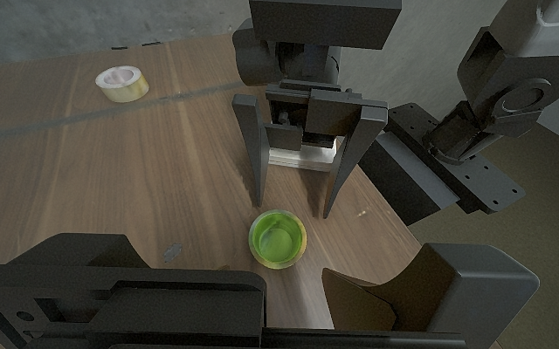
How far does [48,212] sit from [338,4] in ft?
1.172

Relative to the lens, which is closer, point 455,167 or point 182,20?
point 455,167

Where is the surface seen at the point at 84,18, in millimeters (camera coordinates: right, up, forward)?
(-398, 318, 386)

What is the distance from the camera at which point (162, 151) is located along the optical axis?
0.913ft

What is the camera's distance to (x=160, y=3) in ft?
1.352

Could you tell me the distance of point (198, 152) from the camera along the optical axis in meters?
0.280

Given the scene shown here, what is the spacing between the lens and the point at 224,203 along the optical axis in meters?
0.239

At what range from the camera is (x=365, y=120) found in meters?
0.142

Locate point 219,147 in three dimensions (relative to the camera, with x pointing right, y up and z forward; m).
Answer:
(-0.091, 0.040, 0.287)

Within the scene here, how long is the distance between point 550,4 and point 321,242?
26.3cm

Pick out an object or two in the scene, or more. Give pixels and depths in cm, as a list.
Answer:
- tape roll (131,81): 32.1 cm
- green cup (271,242): 21.2 cm

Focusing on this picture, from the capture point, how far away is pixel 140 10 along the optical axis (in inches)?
16.04

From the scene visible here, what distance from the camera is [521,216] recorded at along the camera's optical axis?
1.206 metres

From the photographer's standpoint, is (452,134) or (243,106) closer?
(243,106)

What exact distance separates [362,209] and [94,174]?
35.5cm

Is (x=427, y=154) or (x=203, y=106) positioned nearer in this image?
(x=427, y=154)

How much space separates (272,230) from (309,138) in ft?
0.391

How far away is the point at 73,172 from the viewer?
25.3 centimetres
